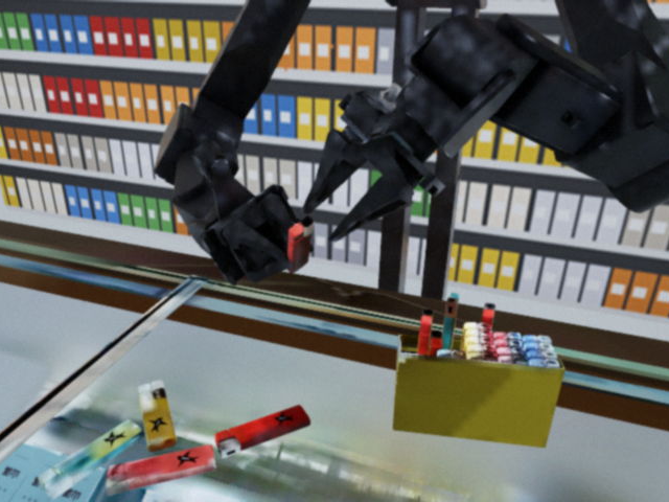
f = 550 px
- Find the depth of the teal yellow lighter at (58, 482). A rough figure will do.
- 16 inches
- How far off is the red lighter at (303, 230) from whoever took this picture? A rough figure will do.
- 18 inches
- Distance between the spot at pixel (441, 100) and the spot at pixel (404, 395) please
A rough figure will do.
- 9 inches
